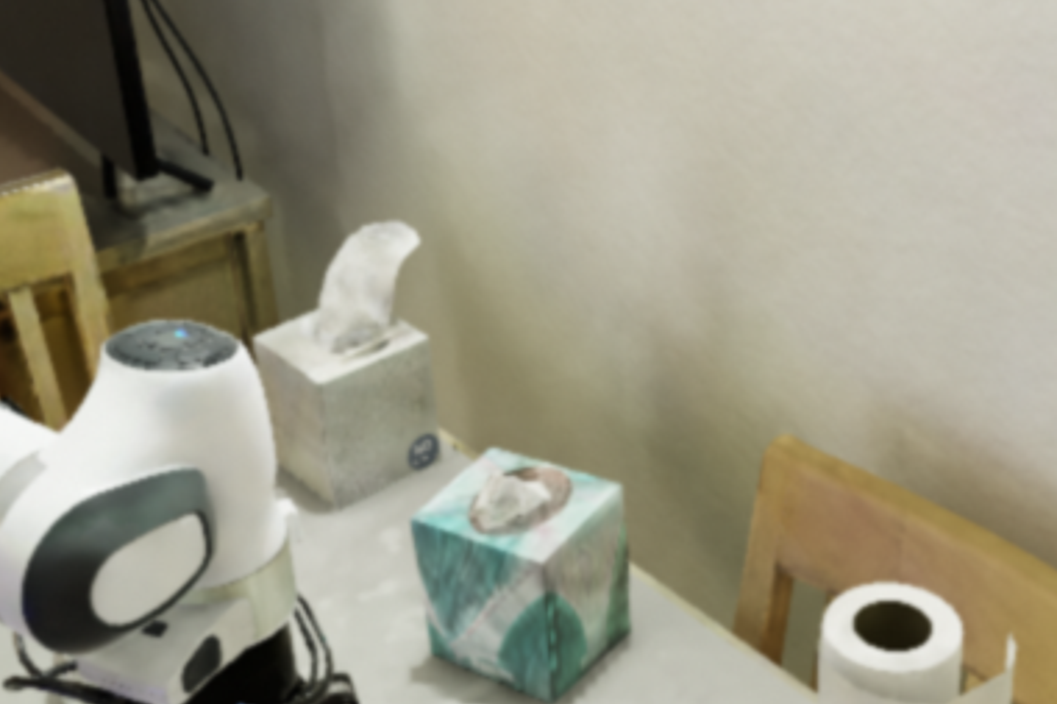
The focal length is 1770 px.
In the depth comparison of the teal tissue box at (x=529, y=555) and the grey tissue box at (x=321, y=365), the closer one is the teal tissue box.
